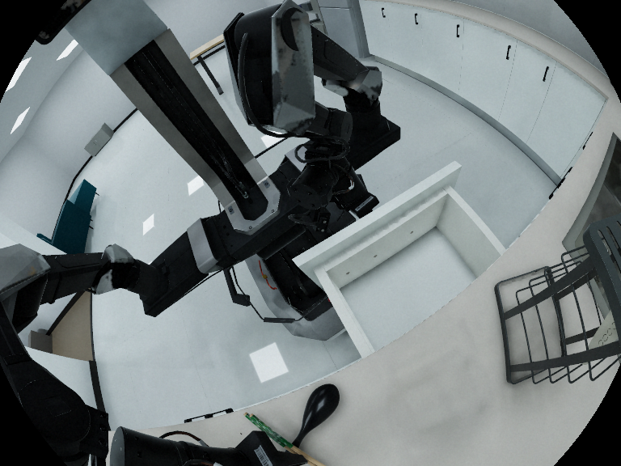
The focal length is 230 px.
Checking: how far is the dark gray rack at pixel x=548, y=292 from my camera right now in cm? A rough figure will do.
From where the picture was taken, the dark gray rack at pixel x=548, y=292 is about 13 centimeters away.
what is distance of the wooden chopstick at pixel x=259, y=425 to the camera
(in cm) A rough figure will do.
From the viewpoint of this photo, the wooden chopstick at pixel x=259, y=425 is 23 centimeters away.
Can you estimate how far the wooden chopstick at pixel x=259, y=425 is from the surface at x=227, y=342 in cm? A rough figure will do.
The real-world distance between the surface at x=227, y=342 and the wooden chopstick at pixel x=259, y=425 is approximately 106 centimeters.
